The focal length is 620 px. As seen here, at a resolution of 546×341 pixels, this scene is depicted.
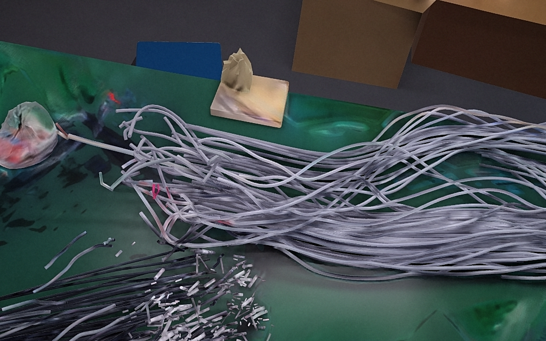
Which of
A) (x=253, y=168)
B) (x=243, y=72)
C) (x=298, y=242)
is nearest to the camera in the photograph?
(x=298, y=242)

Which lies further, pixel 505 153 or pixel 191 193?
pixel 505 153

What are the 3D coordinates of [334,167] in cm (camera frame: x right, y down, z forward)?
(10.6, -0.6, 106.6)

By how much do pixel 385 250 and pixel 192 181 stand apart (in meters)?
0.319

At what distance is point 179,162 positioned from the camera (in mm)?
1006

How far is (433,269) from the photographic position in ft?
3.175

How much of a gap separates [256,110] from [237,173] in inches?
6.64

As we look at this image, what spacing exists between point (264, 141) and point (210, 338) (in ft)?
1.239

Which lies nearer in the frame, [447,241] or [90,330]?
[90,330]

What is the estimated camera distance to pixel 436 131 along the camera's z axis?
3.821 ft

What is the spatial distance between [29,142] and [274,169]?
15.97 inches

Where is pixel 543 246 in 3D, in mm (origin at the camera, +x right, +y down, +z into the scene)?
(435, 123, 1001)

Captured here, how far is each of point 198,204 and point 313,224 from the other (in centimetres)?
18.5

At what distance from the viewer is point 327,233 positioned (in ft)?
3.175

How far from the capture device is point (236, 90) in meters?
1.164

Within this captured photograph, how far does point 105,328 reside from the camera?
685 millimetres

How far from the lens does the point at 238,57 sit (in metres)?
1.137

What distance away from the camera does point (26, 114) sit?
1022mm

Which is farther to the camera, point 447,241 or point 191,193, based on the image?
point 447,241

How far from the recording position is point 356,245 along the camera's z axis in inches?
38.29

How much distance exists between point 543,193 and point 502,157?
0.107 metres

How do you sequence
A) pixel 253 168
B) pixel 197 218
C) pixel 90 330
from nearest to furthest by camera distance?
pixel 90 330 → pixel 197 218 → pixel 253 168

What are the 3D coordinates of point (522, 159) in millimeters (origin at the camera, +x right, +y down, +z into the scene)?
(459, -21, 1142)
